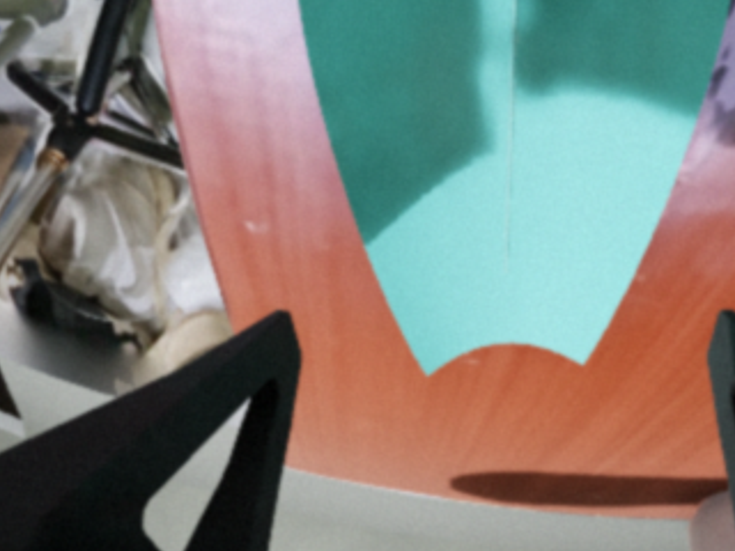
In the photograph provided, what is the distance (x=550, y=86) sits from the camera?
11.0 centimetres

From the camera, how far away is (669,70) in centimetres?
9.5

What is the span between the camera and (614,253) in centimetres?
13.9

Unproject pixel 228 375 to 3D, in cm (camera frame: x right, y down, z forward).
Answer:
(-2.4, 1.7, 9.6)

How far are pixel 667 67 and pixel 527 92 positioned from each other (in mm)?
30

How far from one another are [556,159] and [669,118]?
0.094 ft

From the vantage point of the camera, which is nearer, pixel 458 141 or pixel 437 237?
pixel 458 141

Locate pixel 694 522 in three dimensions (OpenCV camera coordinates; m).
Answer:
(0.197, 0.163, 0.305)

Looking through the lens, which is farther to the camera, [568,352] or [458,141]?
[568,352]

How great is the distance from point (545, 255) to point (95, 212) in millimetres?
572

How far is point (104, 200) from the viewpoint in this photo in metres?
0.602

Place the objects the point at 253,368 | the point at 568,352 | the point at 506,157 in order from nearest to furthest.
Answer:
the point at 253,368 → the point at 506,157 → the point at 568,352

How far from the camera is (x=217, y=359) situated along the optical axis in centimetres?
9.7

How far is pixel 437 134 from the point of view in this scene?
121mm

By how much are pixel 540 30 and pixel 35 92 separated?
609 mm

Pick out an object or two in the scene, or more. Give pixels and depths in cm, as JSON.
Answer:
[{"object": "black tripod stand", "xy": [51, 148], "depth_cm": 50.3}]

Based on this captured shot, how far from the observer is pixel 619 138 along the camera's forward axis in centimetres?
11.4

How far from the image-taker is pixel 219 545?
0.333 ft
